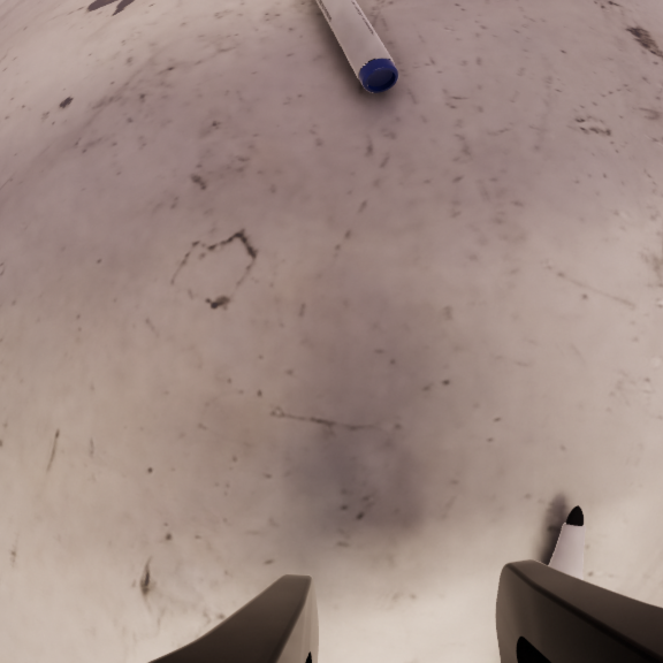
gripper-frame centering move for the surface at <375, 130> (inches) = left by 0.1, up by 4.0
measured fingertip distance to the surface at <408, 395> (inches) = 2.2
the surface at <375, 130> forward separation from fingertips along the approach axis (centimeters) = 7.5
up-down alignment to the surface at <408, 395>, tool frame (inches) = up by 1.0
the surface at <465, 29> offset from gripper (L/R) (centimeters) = right by 3.4
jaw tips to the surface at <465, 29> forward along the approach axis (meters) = 0.094
